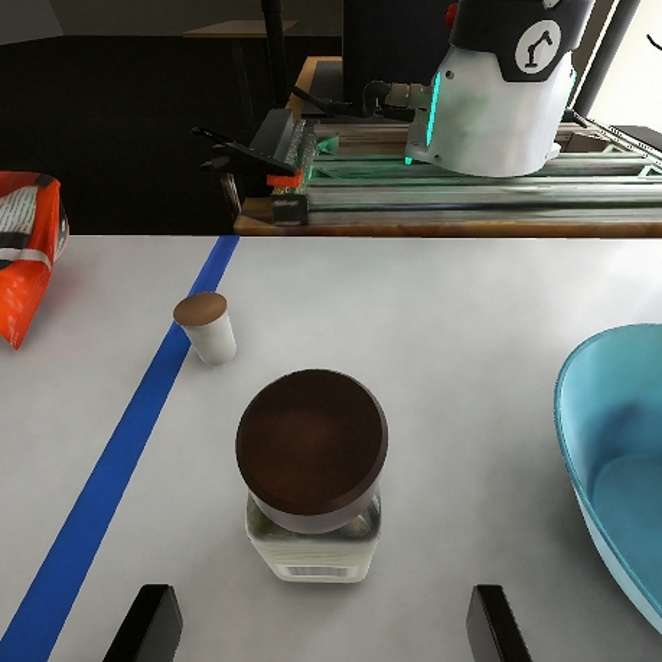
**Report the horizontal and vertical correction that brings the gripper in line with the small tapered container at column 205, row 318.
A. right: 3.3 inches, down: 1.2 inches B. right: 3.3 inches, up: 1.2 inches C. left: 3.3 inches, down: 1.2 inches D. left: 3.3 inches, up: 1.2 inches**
D

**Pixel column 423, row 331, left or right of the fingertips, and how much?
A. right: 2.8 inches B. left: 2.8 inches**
A

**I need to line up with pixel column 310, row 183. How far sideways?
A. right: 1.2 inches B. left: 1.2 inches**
B

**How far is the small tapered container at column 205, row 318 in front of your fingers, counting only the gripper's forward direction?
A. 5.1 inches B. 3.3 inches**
A

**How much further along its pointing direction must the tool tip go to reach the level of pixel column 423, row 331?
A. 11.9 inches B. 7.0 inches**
B

